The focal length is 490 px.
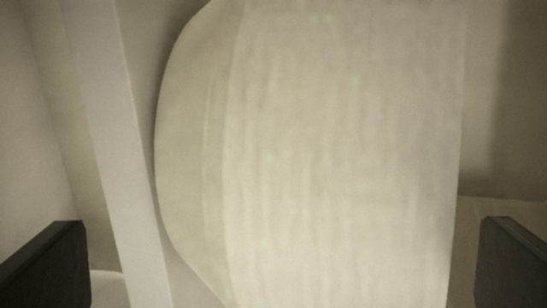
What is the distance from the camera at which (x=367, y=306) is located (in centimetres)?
12.6

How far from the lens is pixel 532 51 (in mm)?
390

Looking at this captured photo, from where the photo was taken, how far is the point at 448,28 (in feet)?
0.37

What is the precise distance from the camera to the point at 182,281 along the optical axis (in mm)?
191

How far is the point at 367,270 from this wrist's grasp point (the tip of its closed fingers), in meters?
0.02

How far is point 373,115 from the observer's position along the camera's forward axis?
0.11m

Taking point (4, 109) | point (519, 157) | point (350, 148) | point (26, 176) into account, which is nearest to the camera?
point (350, 148)

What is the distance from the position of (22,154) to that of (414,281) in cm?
50.3

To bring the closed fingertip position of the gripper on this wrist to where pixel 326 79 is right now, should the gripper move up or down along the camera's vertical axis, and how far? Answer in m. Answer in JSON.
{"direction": "up", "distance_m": 0.038}

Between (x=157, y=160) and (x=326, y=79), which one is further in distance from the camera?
(x=157, y=160)

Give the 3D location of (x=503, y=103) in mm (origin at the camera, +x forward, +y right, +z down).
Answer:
(413, 194, -43)

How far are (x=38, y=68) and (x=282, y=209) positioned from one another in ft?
1.63

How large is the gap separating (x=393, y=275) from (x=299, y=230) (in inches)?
0.98

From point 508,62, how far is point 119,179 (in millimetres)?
347

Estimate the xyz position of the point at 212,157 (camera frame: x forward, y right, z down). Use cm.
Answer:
(12.8, -1.6, 0.1)

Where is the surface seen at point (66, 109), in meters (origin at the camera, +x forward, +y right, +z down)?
(0.546, -0.230, -0.050)

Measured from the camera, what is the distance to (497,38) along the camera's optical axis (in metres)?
0.39

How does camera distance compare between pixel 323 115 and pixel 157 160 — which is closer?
pixel 323 115

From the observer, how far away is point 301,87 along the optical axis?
0.12m

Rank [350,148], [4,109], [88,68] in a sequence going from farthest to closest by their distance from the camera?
[4,109], [88,68], [350,148]

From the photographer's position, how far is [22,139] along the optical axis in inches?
20.44

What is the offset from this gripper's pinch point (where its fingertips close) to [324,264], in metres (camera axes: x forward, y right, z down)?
(0.003, 0.011, 0.008)

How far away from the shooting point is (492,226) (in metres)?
0.10

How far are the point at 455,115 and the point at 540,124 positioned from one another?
0.35 m

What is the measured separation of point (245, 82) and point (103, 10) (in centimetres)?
4.9

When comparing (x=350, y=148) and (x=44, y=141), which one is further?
(x=44, y=141)

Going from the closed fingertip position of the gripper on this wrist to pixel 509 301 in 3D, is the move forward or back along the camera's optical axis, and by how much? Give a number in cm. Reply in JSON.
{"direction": "back", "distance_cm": 2.8}
